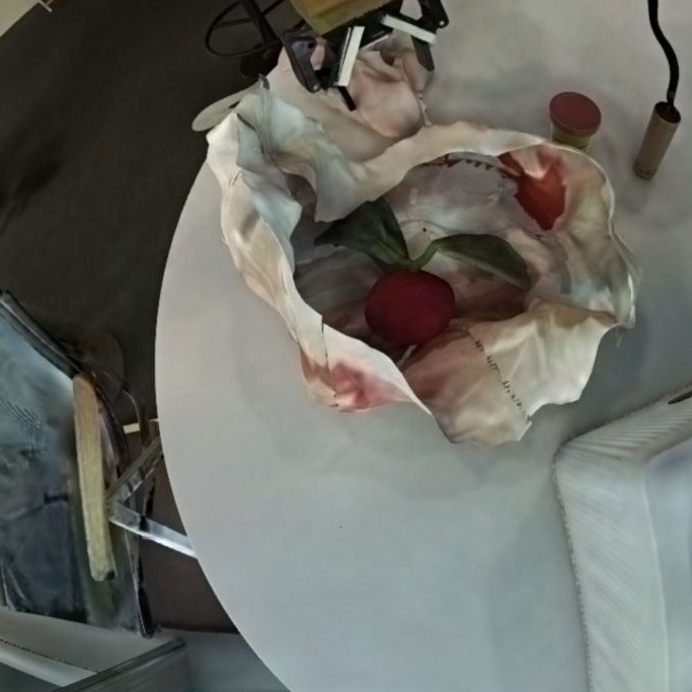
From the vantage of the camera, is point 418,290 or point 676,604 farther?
point 418,290

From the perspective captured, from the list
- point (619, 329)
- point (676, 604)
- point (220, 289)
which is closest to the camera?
point (676, 604)

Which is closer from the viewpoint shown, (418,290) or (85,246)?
(418,290)

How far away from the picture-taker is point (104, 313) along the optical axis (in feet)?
4.889

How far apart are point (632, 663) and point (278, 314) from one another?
0.405 m

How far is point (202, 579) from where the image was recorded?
1142 mm

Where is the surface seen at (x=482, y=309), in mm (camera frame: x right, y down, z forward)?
(116, -31, 364)

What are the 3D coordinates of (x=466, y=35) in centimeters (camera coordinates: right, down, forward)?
(16.4, -37.8, 44.4)

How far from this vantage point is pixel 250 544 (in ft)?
1.230

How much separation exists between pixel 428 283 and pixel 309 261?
142 millimetres

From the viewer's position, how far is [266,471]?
1.274 ft

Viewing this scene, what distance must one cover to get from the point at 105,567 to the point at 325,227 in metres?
0.672

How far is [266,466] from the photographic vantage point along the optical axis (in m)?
0.390

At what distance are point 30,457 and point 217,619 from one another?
0.715 m

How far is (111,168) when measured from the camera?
1704 mm

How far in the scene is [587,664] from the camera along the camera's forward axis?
10.62 inches

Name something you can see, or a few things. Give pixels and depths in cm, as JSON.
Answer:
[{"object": "folding chair", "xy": [78, 513], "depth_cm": 88.5}, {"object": "metal cylinder", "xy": [651, 155], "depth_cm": 31.4}]

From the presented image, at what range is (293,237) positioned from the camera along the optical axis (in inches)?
17.24
